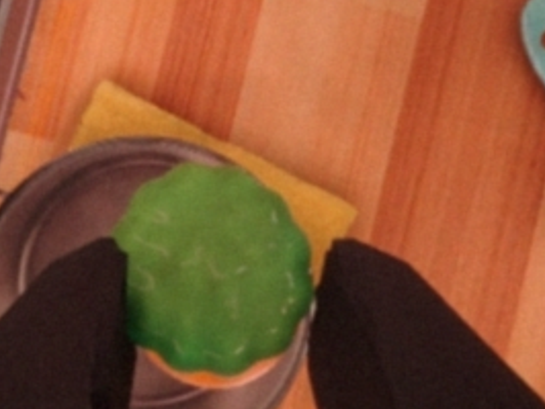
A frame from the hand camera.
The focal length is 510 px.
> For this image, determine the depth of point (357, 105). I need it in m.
0.187 m
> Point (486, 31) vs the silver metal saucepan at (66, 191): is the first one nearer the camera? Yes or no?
No
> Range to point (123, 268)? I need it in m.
0.068 m
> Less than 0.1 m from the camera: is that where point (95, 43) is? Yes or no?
No
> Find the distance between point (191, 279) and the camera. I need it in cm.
6.9 cm
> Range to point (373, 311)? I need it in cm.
6.6 cm
